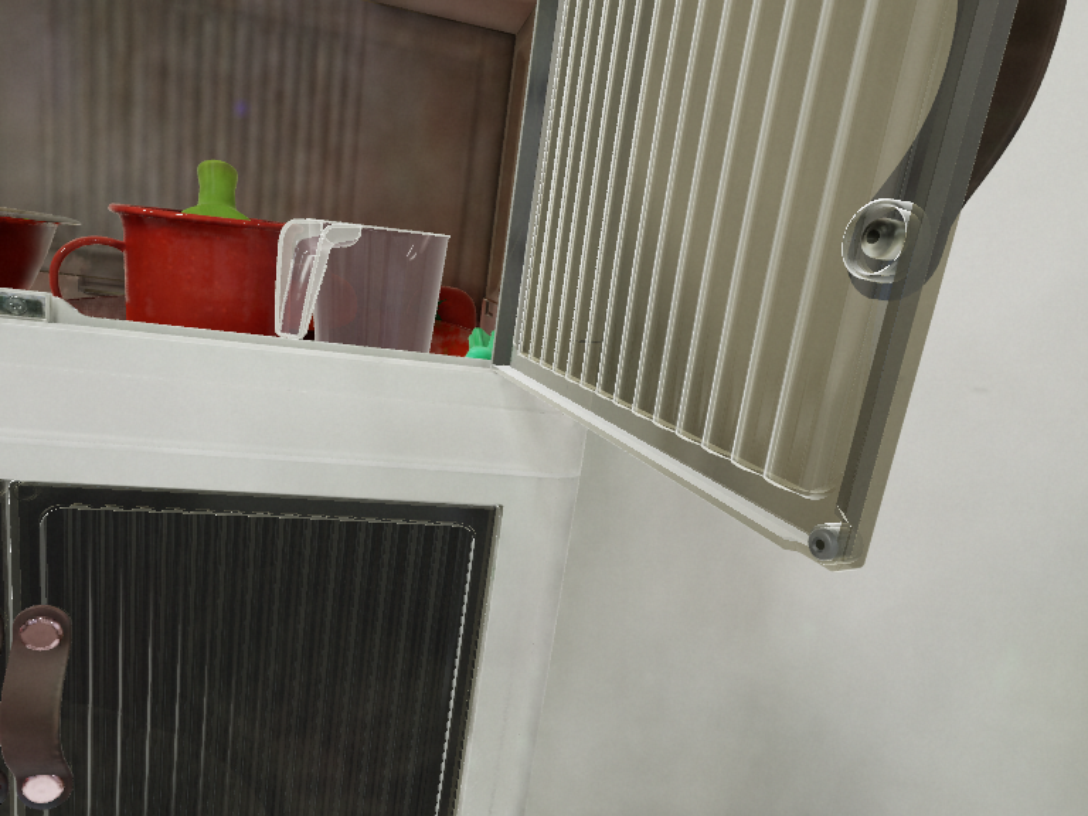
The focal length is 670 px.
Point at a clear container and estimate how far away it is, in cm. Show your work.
Pixel: (404, 272)
Edge pixels: (276, 275), (439, 294)
Span in pixels = sqrt((439 - 276)^2 + (294 - 275)^2) = 164 px
Physical span: about 9.3 cm
Depth = focal length * physical span / span in pixels = 670 * 9.3 / 164 = 38.0 cm
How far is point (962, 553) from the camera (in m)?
0.59
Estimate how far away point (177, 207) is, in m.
0.51
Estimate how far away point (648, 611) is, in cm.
63.6
